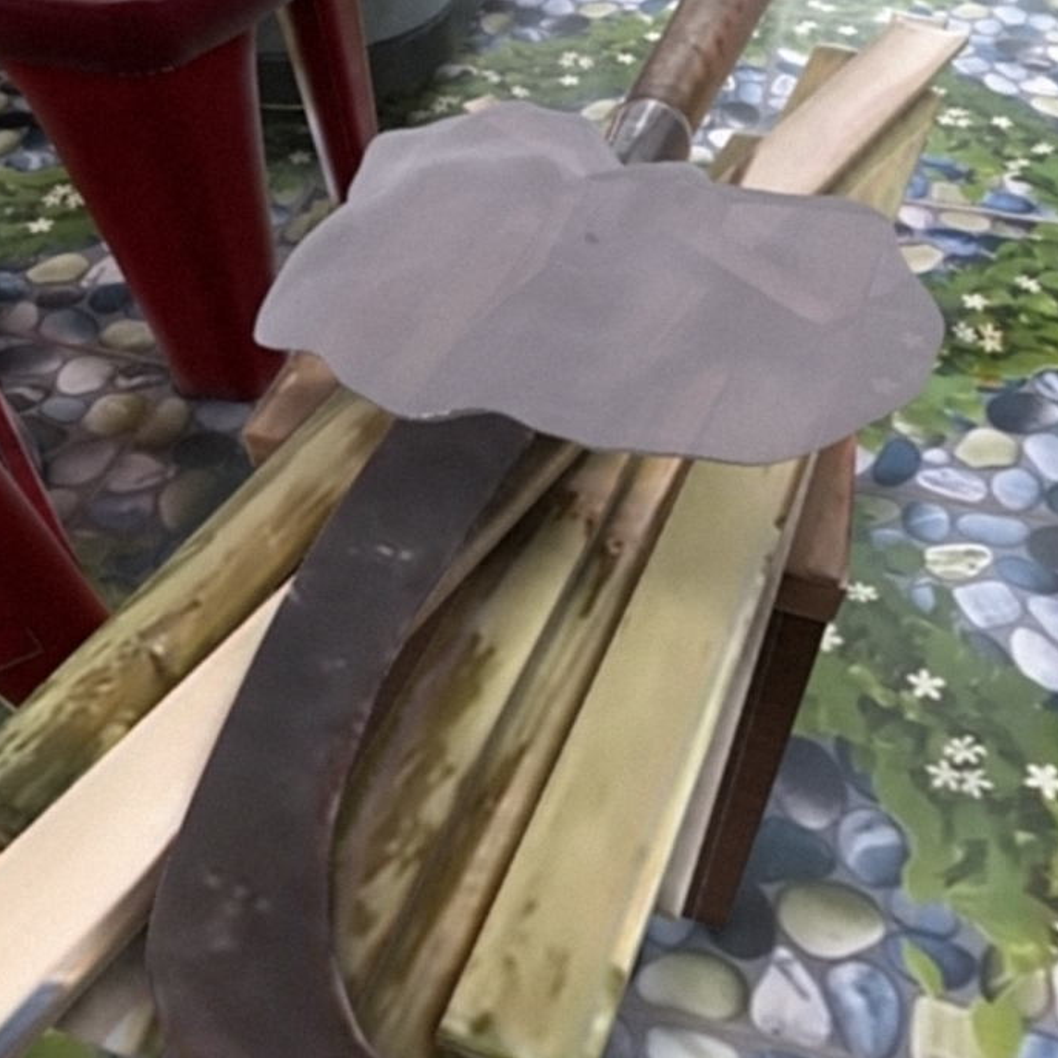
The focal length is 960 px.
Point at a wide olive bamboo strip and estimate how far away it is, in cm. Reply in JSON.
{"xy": [661, 653], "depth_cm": 27.8}
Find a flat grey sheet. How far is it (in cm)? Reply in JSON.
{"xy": [487, 291], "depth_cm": 27.6}
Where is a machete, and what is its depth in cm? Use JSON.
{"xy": [224, 949], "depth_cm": 21.8}
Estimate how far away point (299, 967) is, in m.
0.215
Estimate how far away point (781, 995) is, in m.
0.492
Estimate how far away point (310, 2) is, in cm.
74.8
